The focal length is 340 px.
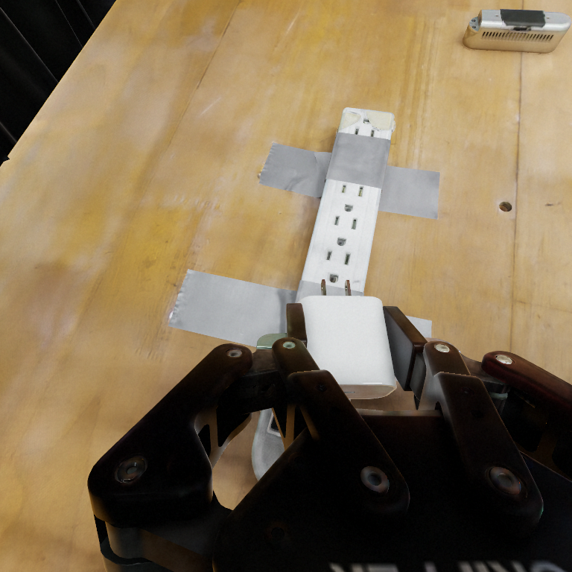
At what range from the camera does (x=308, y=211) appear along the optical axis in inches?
10.91

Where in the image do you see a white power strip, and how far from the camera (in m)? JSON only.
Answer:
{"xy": [343, 211], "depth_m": 0.243}

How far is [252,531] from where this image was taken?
0.195 feet

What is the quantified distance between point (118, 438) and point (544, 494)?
232mm

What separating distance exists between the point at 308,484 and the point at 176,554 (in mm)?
28

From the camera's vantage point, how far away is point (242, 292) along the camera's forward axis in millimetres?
254

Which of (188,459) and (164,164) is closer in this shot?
(188,459)

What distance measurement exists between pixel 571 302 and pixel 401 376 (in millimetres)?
187

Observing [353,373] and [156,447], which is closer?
[156,447]

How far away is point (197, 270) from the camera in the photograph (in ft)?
0.865

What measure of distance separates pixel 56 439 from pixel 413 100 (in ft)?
1.309

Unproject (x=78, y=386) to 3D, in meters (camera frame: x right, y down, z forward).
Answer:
(-0.146, 0.071, 0.236)

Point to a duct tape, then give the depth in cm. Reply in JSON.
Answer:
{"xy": [284, 170], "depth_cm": 29.4}

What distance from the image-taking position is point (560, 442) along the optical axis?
0.096m

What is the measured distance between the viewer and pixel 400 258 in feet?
0.843

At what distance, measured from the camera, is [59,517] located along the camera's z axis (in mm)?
207

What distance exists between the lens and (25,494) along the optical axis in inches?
8.39

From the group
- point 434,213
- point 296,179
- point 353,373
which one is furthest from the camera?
point 296,179

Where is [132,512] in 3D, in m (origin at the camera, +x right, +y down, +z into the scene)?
(-0.029, 0.043, 0.063)
